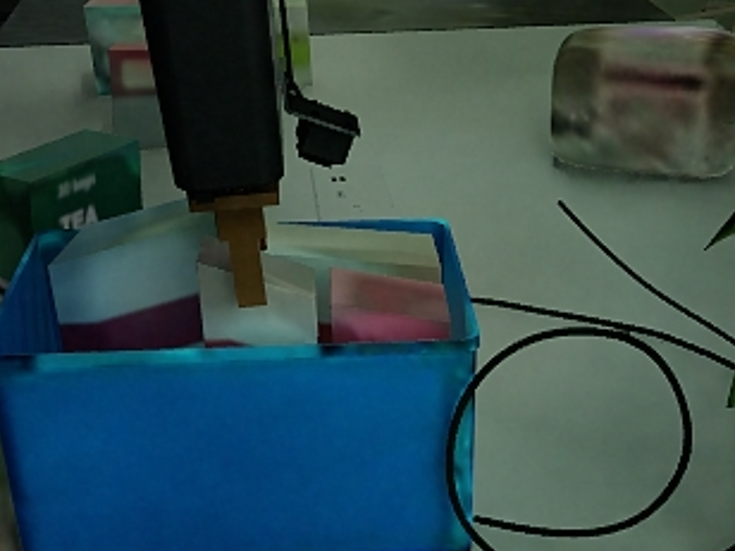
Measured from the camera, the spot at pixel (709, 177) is 114.8 cm away.
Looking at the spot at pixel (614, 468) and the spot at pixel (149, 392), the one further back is the spot at pixel (614, 468).
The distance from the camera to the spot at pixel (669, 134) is 112.1 cm.
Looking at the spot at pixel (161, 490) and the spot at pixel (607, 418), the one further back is the spot at pixel (607, 418).
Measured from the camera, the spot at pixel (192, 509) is 58.1 cm away.
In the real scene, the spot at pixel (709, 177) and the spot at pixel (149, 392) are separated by 76.8 cm, point to point.
